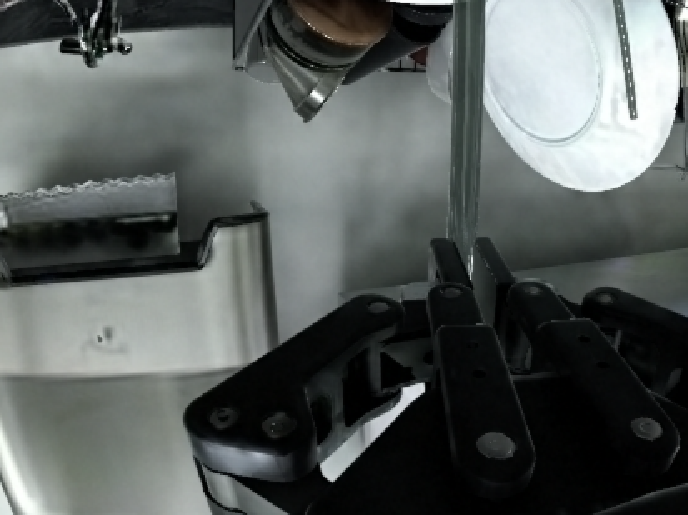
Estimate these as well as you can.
Q1. How far does the straw at (462, 174) lie from the point of view of this shot in millimetres?
A1. about 152 mm

Q2. Quick one: how much further out is the spot at (150, 257) than the spot at (508, 492) in millimetres?
A2. about 461 mm

Q3. Give me the direct distance from the straw at (462, 174) to the spot at (632, 174). Give it in millimetres.
A3. about 281 mm

Q4. I'd like the distance from the camera to the spot at (440, 417). Give it in millimetres.
A4. about 86 mm

Q5. Has the spot at (632, 174) got more than 500 mm of space between it and the camera?
A5. no

Q6. Depth of the spot at (500, 450) from the viewer in millimetres?
A6. about 69 mm

Q7. What margin of depth does the spot at (623, 164) have over the spot at (567, 475) in millimetres?
A7. about 286 mm

Q8. Give me the direct distance from the spot at (500, 450) to the spot at (508, 492). Give it in millimetres.
A8. about 6 mm

